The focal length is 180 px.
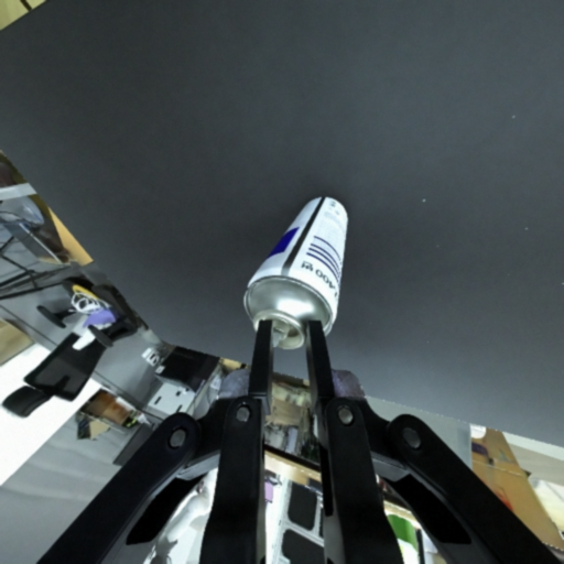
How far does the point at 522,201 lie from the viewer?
0.567ft

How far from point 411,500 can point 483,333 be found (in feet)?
1.069

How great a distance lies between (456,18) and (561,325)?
13.52 inches

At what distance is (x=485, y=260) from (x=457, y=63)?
188 mm

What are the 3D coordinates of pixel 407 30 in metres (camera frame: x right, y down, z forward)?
(0.093, -0.188, 0.137)

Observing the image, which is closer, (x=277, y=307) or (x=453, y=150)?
(x=277, y=307)

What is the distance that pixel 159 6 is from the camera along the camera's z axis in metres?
0.168

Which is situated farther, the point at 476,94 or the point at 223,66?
the point at 223,66

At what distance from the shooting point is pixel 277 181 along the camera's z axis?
22.8cm

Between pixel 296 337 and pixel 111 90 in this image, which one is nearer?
pixel 296 337

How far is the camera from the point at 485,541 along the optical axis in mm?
41

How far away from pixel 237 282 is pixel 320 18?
324mm

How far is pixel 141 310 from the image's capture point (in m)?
0.574

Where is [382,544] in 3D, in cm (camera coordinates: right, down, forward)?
(2.1, 5.4, 3.8)

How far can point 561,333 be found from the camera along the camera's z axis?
0.234 m

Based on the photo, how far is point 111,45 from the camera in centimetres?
19.6

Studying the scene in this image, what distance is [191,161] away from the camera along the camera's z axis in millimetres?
245
